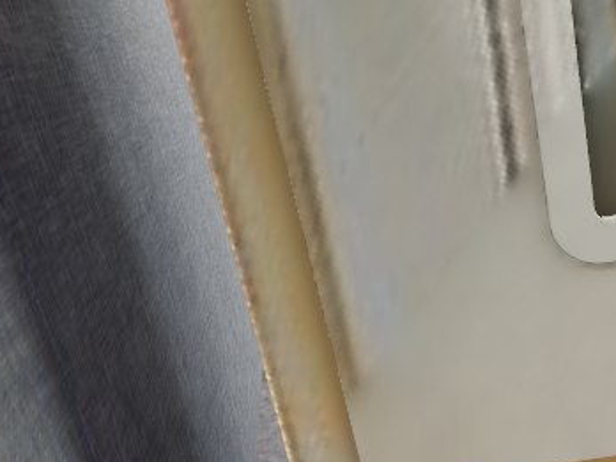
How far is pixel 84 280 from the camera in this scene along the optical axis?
293 millimetres

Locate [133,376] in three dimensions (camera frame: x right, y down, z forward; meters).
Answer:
(-0.088, 0.073, 0.331)

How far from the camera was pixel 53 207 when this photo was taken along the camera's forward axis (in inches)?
10.91

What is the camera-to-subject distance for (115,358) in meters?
0.312

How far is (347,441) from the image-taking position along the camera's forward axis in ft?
0.716

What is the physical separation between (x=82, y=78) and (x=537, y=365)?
264 mm

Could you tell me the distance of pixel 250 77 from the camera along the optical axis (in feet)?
0.599

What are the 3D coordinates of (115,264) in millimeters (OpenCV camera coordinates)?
(-100, 18, 340)

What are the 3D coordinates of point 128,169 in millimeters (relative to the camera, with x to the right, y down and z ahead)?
(-110, -37, 398)

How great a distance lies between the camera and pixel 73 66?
339mm

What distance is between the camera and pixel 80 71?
0.349 meters

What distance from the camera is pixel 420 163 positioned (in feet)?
0.614

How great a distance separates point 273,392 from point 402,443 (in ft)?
0.140

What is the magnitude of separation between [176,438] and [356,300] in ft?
0.733

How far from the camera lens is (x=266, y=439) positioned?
2.070 ft
